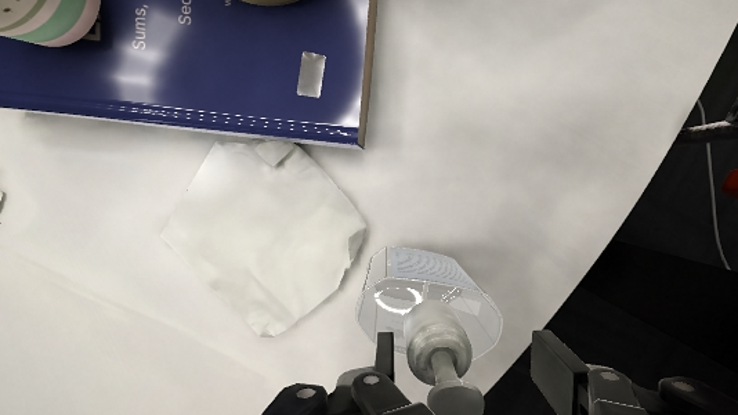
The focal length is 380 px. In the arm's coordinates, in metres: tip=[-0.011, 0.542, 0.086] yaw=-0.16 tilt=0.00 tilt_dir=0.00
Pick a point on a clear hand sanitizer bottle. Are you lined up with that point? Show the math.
Clear hand sanitizer bottle: at (424, 296)
Spot straight below the gripper: (452, 329)
Error right in the image ≈ -0.014 m
Error up in the image ≈ 0.016 m
Image right, in the arm's axes = (cos(yaw), sin(yaw)) = (cos(-0.16), sin(-0.16)) = (0.987, -0.159)
Image up, in the arm's axes = (-sin(yaw), cos(yaw)) = (0.159, 0.987)
Move = error right × image right + error up × image up = -0.014 × (0.987, -0.159) + 0.016 × (0.159, 0.987) = (-0.011, 0.018) m
Target = tip + move = (-0.011, 0.542) + (-0.011, 0.018) = (-0.022, 0.560) m
Length of the move = √((-0.011)² + 0.018²) = 0.021 m
Lined up (within 0.02 m)? 0.021 ≥ 0.02, so no
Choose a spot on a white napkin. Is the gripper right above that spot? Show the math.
White napkin: at (259, 233)
Spot straight below the gripper: (452, 329)
Error right in the image ≈ -0.128 m
Error up in the image ≈ 0.034 m
Image right, in the arm's axes = (cos(yaw), sin(yaw)) = (cos(-0.16), sin(-0.16)) = (0.987, -0.159)
Image up, in the arm's axes = (-sin(yaw), cos(yaw)) = (0.159, 0.987)
Move = error right × image right + error up × image up = -0.128 × (0.987, -0.159) + 0.034 × (0.159, 0.987) = (-0.121, 0.054) m
Target = tip + move = (-0.011, 0.542) + (-0.121, 0.054) = (-0.132, 0.596) m
Length of the move = √((-0.121)² + 0.054²) = 0.133 m
Lined up (within 0.02 m)? 0.133 ≥ 0.02, so no
